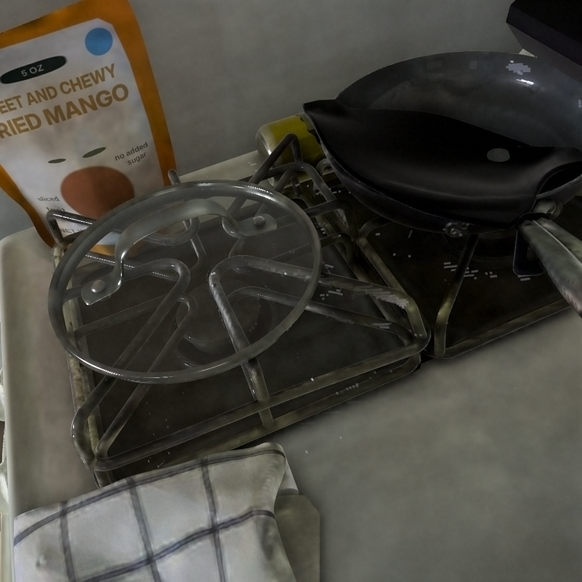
Q: The black curved sheet at column 444, row 186 — depth? Give it in millimetres. Answer in JSON.
A: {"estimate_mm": 395}
Q: What's the distance from my viewpoint to the stove grate at column 89, row 461? Give it in millimetres. Answer in JSON.
A: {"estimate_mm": 331}
Q: Let me know the depth of point column 352, row 497. Give it in millimetres. Answer in JSON.
A: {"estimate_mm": 341}
Q: Estimate the distance between the camera and point column 418, row 543. Give it in millimetres. Answer in JSON.
A: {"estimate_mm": 318}
Q: Looking at this photo, what's the depth of point column 288, row 82? Give it in millimetres. Answer in JSON.
A: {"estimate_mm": 586}
